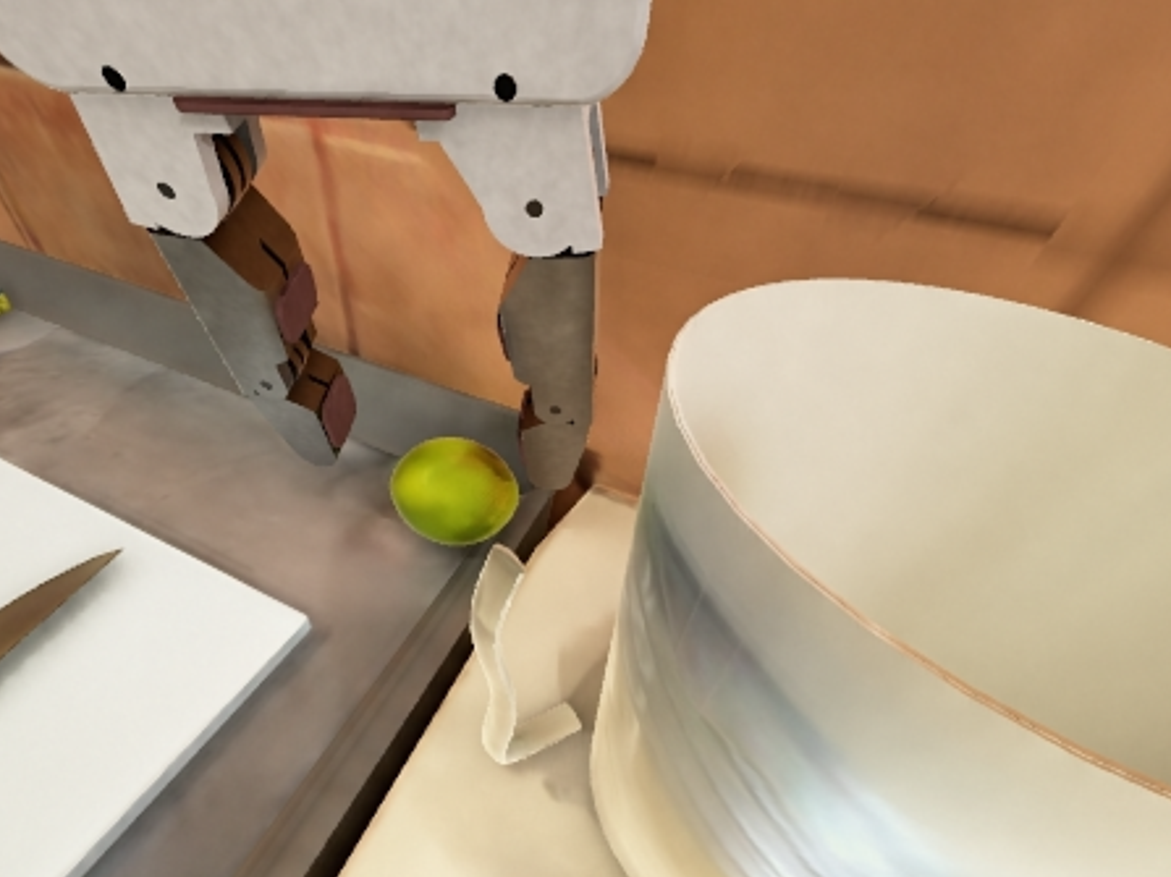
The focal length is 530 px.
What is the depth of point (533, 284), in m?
0.16
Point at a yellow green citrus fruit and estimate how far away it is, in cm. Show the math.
Location: (438, 472)
Edges: (390, 490), (518, 490)
Apparent span = 518 - 390 = 128 px
Physical span ≈ 7.0 cm
Distance from the camera = focal length · physical span / apparent span = 530 · 7.0 / 128 = 29.0 cm
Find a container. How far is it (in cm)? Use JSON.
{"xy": [1015, 569], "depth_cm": 14.9}
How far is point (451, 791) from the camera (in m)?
0.20
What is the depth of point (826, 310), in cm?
13.9
